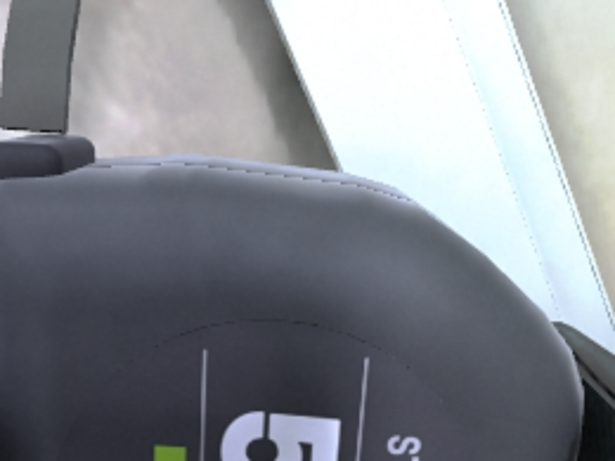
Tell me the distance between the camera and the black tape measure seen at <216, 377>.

Around 65 mm.

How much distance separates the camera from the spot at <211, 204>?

Around 66 mm.

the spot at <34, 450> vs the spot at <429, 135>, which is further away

The spot at <429, 135>.

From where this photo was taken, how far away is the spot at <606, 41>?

Around 164 mm.

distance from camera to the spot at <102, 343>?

Around 65 mm.

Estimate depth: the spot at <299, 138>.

Around 165 mm.

